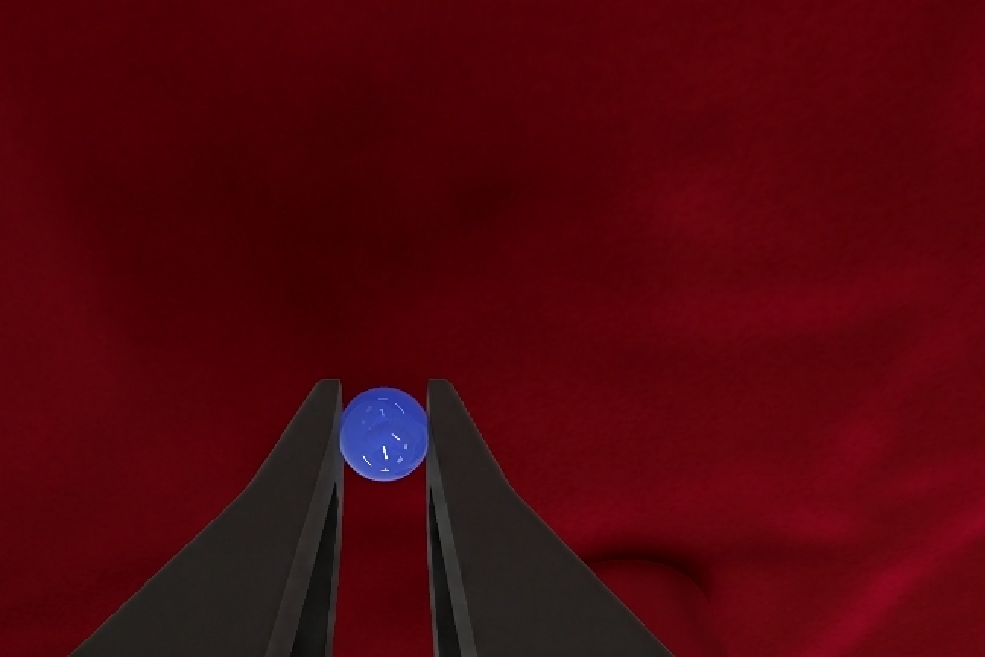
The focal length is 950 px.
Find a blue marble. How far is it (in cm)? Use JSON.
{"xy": [400, 435], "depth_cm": 13.2}
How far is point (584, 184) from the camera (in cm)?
17.4
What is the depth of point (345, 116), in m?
0.167
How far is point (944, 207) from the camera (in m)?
0.174
